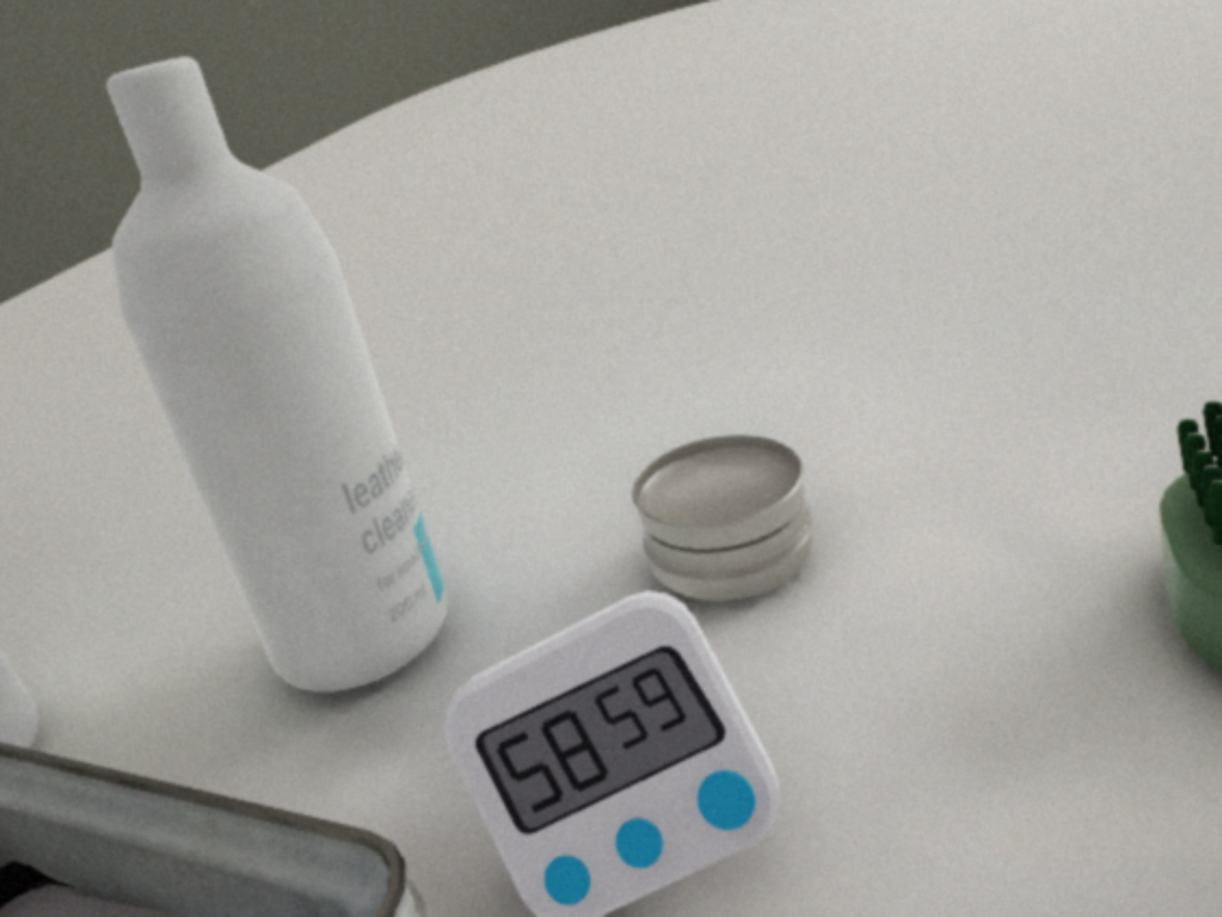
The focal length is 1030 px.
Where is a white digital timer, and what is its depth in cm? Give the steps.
Location: (602, 786)
Edge pixels: (484, 823), (737, 697)
Span in the image = sqrt((737 - 484)**2 + (823 - 697)**2) = 283 px
Real span ~ 6.2 cm
Depth = focal length * real span / span in the image = 1030 * 6.2 / 283 = 22.6 cm
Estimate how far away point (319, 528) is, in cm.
30.2
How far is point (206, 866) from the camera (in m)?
0.198
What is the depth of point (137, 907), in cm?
22.4
